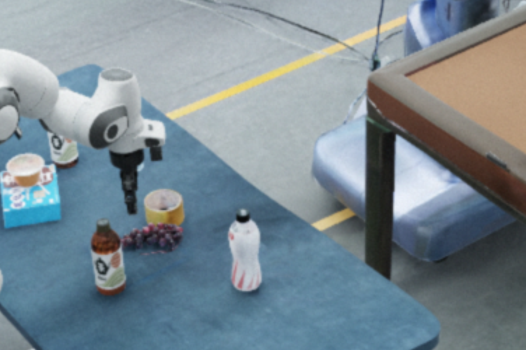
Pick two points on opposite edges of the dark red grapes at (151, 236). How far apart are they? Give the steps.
Actual size: about 14.0 cm
Edges: (123, 236), (182, 237)
Size in the image = sqrt((182 - 123)^2 + (237 - 236)^2) = 59 px
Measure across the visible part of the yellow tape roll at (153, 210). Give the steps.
Actual size: about 8.8 cm
Edges: (145, 208), (183, 206)
Size in the image = sqrt((183 - 145)^2 + (208 - 206)^2) = 38 px
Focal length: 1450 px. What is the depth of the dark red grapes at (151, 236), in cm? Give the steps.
Distance = focal length * actual size / size in the image = 1450 * 14.0 / 59 = 344.1 cm
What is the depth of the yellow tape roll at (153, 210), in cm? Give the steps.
Distance = focal length * actual size / size in the image = 1450 * 8.8 / 38 = 335.8 cm
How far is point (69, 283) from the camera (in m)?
3.295
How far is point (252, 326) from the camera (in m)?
3.127
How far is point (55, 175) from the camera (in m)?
3.540
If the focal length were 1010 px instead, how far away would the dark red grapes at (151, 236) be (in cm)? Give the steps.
Distance = focal length * actual size / size in the image = 1010 * 14.0 / 59 = 239.7 cm
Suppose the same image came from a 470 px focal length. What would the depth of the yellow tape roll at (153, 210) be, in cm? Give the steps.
Distance = focal length * actual size / size in the image = 470 * 8.8 / 38 = 108.8 cm
